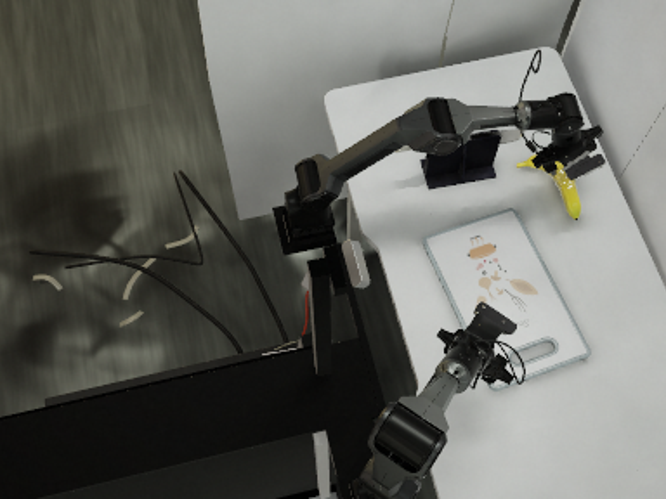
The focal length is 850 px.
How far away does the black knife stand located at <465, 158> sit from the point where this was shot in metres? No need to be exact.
1.8 m
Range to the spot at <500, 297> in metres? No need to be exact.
1.8 m
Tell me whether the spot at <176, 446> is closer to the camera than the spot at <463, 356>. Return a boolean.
false
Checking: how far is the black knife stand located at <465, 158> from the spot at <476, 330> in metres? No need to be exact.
0.5 m
